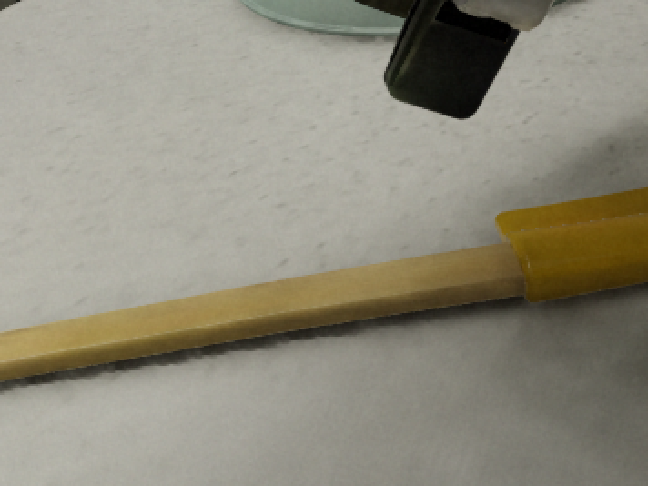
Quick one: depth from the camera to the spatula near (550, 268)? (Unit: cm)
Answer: Somewhere near 27.8 centimetres.
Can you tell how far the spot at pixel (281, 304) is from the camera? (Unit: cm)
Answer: Close to 28.0 centimetres.
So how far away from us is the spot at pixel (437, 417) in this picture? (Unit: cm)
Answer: Roughly 25.3 centimetres.
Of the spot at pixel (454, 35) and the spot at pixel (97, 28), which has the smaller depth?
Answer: the spot at pixel (454, 35)
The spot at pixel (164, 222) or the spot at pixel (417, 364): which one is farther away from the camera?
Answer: The spot at pixel (164, 222) is more distant.
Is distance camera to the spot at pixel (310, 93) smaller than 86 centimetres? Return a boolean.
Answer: True
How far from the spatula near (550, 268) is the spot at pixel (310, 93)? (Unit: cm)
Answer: 13.8 centimetres
